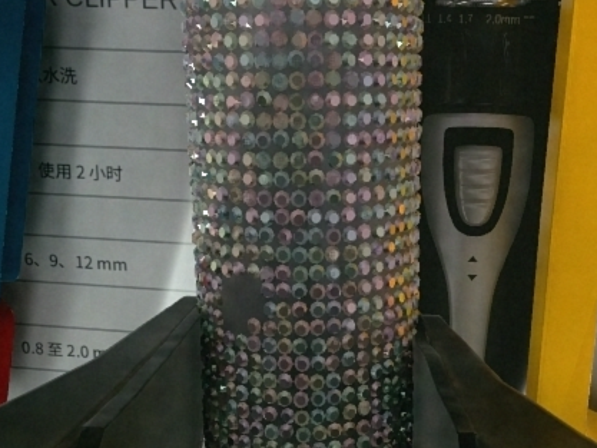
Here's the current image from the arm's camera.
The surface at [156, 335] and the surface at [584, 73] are 0.08 m apart.
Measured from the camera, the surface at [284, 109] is 0.12 m away.
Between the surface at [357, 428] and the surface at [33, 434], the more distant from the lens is the surface at [357, 428].
